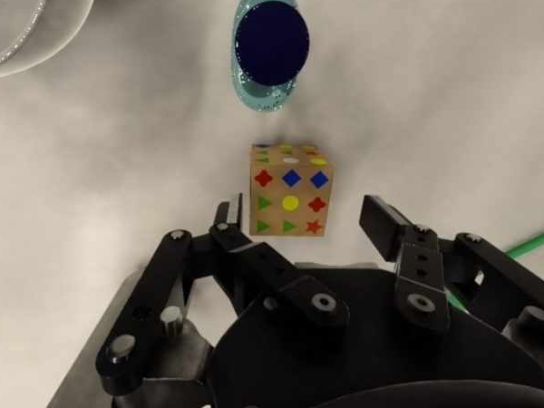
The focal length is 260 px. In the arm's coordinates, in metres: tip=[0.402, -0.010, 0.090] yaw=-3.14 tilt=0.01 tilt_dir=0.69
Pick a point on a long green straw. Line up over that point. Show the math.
Long green straw: pixel (517, 253)
Going straight down, the gripper lands at: (297, 200)
Error right in the image ≈ 0.230 m
Error up in the image ≈ -0.076 m
Image right, in the arm's axes = (cos(yaw), sin(yaw)) = (cos(-3.14), sin(-3.14)) = (-1.000, -0.002)
Image up, in the arm's axes = (-sin(yaw), cos(yaw)) = (0.002, -1.000)
Move = error right × image right + error up × image up = 0.230 × (-1.000, -0.002) + (-0.076) × (0.002, -1.000) = (-0.230, 0.076) m
Goal = tip + move = (0.402, -0.010) + (-0.230, 0.076) = (0.172, 0.066) m
Distance to move = √((-0.230)² + 0.076²) = 0.242 m
Lined up to begin with (within 0.02 m)? 0.242 ≥ 0.02, so no
